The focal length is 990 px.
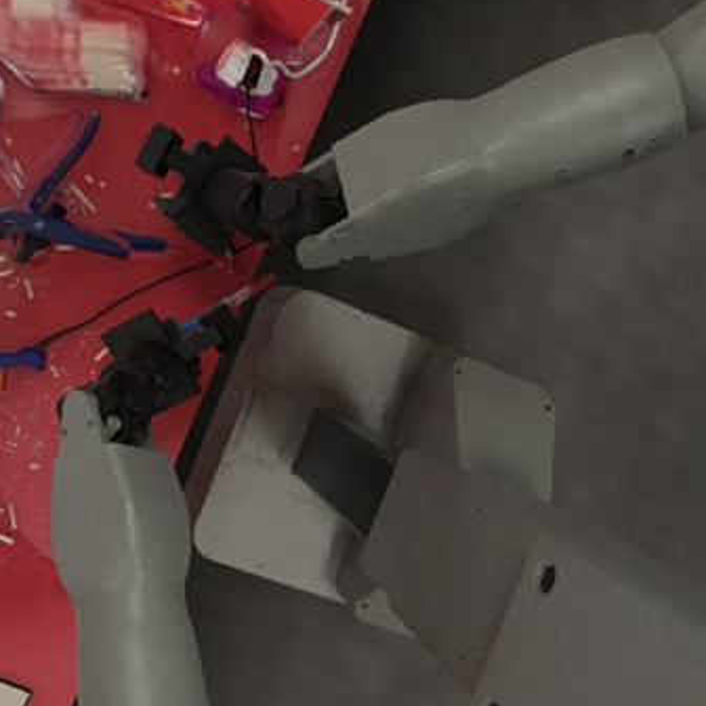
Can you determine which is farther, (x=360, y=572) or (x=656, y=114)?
(x=360, y=572)

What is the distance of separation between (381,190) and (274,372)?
0.928m

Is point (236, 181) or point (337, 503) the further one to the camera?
point (337, 503)

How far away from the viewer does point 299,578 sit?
69.41 inches

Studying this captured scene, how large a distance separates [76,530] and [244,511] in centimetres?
90.1

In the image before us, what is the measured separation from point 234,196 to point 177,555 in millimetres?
325

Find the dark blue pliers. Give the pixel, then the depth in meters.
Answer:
(40, 225), 1.065 meters

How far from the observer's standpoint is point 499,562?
39.14 inches

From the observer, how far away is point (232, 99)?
3.646ft

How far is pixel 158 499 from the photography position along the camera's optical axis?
0.852m

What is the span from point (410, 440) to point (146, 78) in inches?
32.66

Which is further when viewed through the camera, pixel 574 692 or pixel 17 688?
pixel 17 688

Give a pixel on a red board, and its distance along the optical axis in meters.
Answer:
[307, 9], 1.053 meters

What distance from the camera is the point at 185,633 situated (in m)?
0.820

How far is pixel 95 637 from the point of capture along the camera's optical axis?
31.31 inches

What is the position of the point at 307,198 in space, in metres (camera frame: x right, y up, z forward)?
(-0.039, 0.131, 0.835)

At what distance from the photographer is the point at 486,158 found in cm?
80.1

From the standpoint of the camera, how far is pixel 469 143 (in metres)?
0.803

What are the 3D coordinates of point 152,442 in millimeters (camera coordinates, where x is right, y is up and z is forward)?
(-187, -83, 912)
